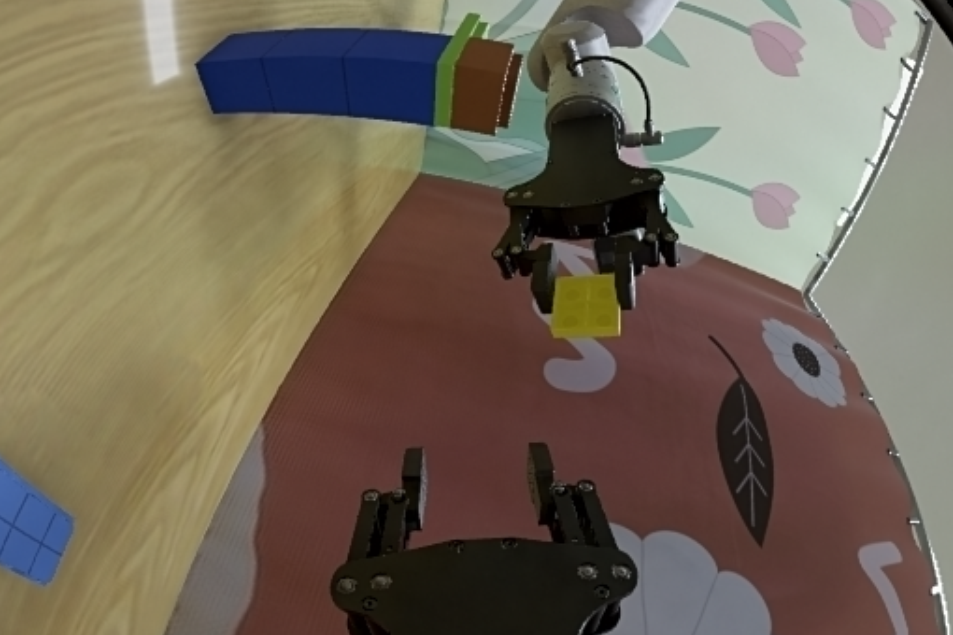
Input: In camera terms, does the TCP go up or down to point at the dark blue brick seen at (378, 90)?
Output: up
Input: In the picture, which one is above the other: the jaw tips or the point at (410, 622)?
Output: the jaw tips
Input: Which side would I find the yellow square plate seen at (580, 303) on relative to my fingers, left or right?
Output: right
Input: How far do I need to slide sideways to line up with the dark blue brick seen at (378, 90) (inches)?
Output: 1.6 in left
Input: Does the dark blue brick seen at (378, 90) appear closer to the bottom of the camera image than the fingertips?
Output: no
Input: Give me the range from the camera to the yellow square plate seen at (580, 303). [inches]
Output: around 7.4 in
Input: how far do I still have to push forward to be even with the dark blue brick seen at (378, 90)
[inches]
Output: around 1.7 in
